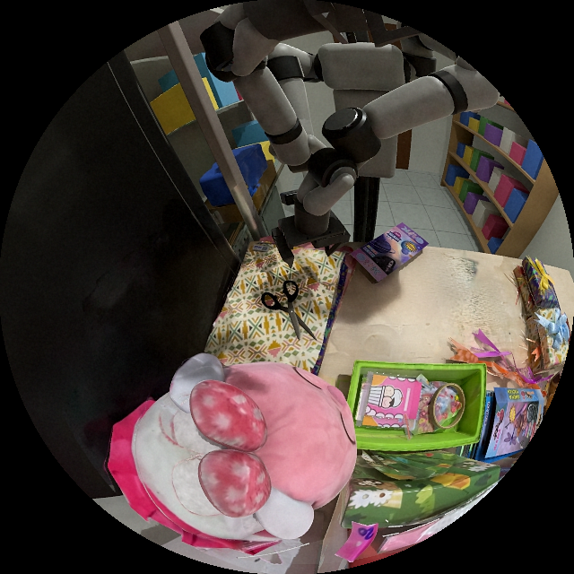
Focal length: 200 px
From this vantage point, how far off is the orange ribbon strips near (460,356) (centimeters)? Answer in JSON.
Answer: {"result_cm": 26.3}
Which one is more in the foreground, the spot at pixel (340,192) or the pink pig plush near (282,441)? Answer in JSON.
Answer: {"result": "pink pig plush near (282,441)"}
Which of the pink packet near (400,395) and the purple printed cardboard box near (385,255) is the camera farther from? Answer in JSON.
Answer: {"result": "purple printed cardboard box"}
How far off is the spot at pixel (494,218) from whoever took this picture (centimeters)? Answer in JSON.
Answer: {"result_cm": 96.0}
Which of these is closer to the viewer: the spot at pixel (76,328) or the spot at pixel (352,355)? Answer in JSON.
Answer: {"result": "spot at pixel (76,328)"}
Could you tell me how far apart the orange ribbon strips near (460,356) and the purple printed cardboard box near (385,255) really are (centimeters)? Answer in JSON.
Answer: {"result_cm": 28.5}
